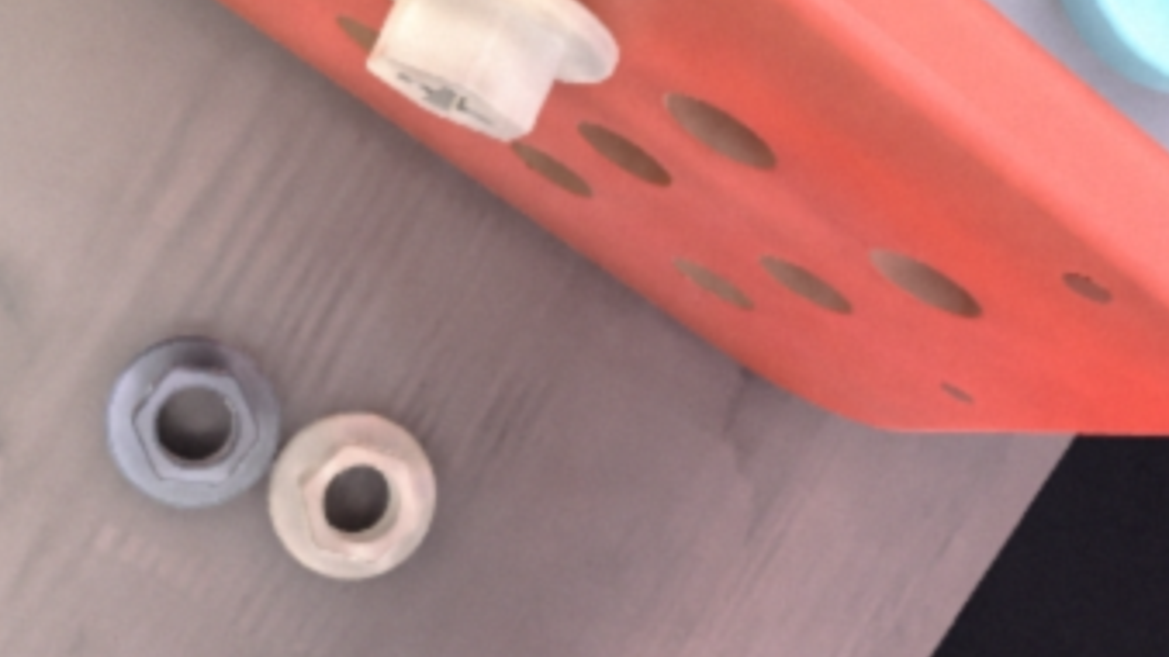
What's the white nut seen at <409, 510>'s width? ~32 mm
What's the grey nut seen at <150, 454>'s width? ~32 mm
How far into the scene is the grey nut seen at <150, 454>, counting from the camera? ~277 mm
